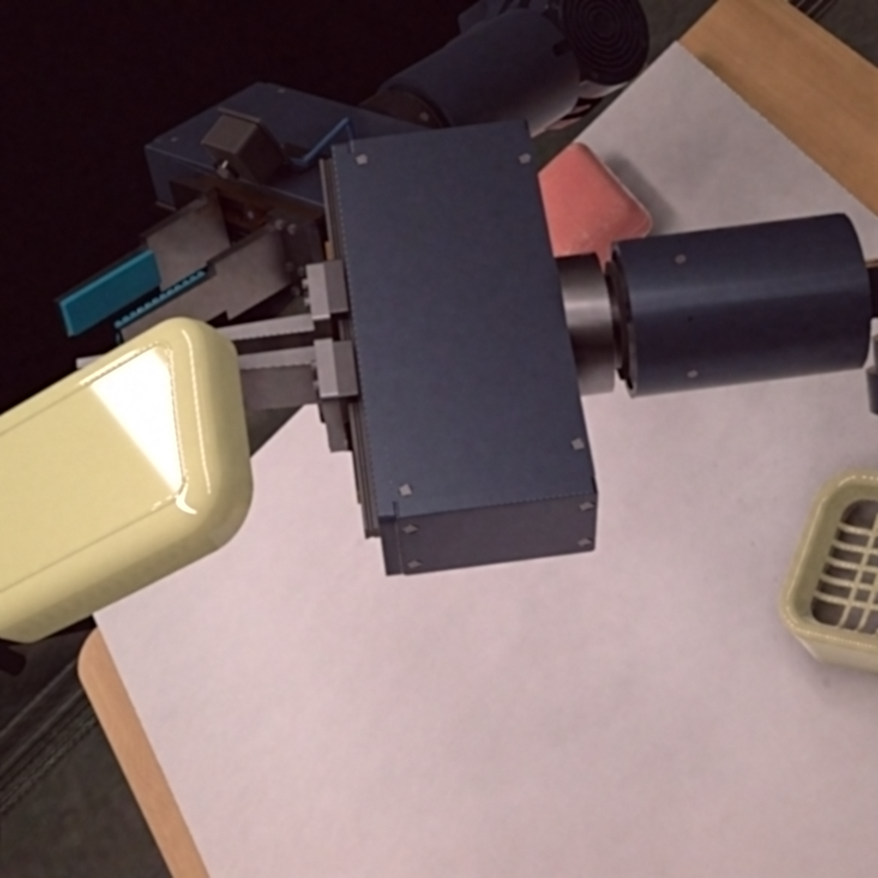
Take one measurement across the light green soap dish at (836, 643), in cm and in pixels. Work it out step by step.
True size ≈ 8.6 cm
Opposite edges: (828, 479), (828, 665)
Apparent size = 665 - 479 = 186 px
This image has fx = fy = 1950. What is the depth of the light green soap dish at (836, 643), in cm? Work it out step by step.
Depth = focal length × true size / apparent size = 1950 × 8.6 / 186 = 90.2 cm
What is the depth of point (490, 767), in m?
0.989
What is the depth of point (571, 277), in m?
0.677
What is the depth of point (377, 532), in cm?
64.5
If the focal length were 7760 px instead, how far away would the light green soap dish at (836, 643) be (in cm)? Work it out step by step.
Depth = focal length × true size / apparent size = 7760 × 8.6 / 186 = 358.8 cm
